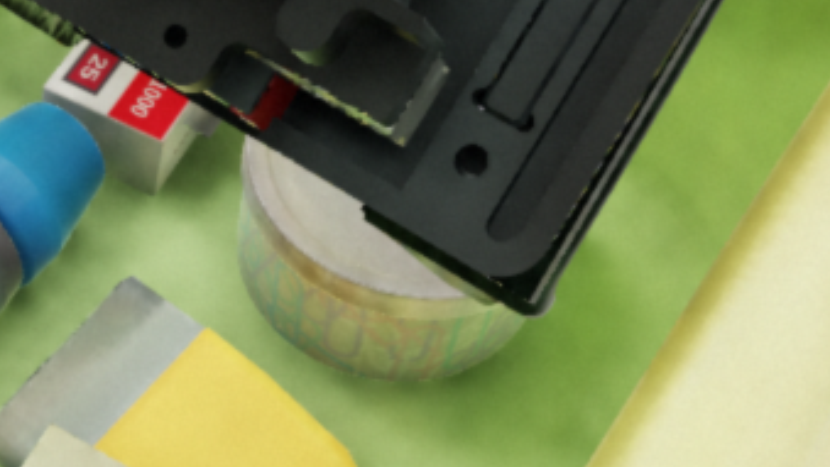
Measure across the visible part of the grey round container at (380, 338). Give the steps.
Real size ≈ 4.8 cm
Edges: (237, 257), (477, 364)
Apparent size = √((477 − 237)² + (364 − 257)²) = 263 px
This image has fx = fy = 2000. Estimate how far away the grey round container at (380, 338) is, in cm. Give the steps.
Depth = focal length × real size ÷ apparent size = 2000 × 4.8 ÷ 263 = 36.5 cm
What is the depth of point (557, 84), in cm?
19.7
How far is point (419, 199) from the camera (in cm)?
19.8
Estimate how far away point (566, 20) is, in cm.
19.8
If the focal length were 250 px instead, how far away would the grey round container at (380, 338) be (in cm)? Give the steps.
Depth = focal length × real size ÷ apparent size = 250 × 4.8 ÷ 263 = 4.6 cm
